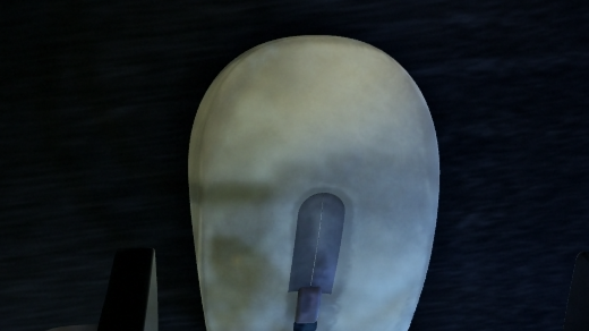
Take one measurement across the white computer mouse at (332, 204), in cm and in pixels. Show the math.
Actual size ≈ 5.9 cm
Edges: (190, 204), (438, 204)
Size in pixels = 438 - 190 = 248 px
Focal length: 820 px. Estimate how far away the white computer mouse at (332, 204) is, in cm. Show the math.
Distance from the camera = focal length × actual size / size in pixels = 820 × 5.9 / 248 = 19.5 cm
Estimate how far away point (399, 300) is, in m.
0.207
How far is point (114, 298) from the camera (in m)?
0.136
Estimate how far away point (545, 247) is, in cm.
23.1
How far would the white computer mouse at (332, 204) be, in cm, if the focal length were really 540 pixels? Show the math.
Distance from the camera = focal length × actual size / size in pixels = 540 × 5.9 / 248 = 12.8 cm
